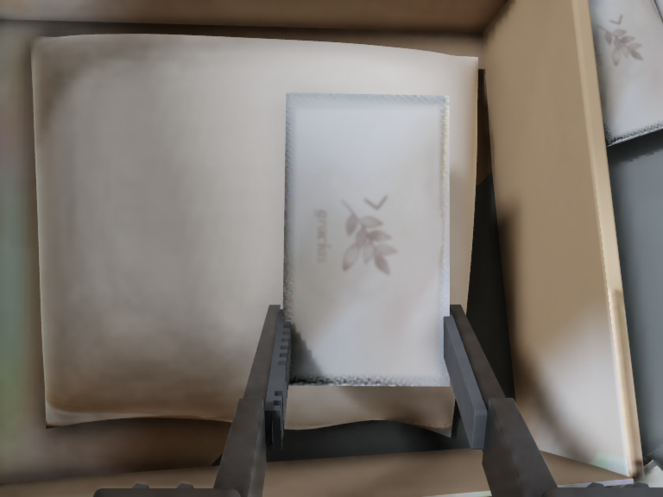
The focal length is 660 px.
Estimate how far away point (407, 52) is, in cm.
28.2
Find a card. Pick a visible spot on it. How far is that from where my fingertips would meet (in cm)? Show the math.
Where the fingertips would meet: at (364, 323), depth ≈ 21.0 cm
Card: at (352, 332), depth ≈ 20.1 cm
Ahead = object depth - fingertip depth = 20.1 - 21.0 = -0.9 cm
Right of the fingertips ≈ -0.4 cm
Down from the fingertips ≈ 0.2 cm
Distance = sqrt(ahead^2 + right^2 + down^2) = sqrt((-0.9)^2 + (-0.4)^2 + 0.2^2) = 1.0 cm
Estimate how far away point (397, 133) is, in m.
0.20
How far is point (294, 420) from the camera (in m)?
0.27
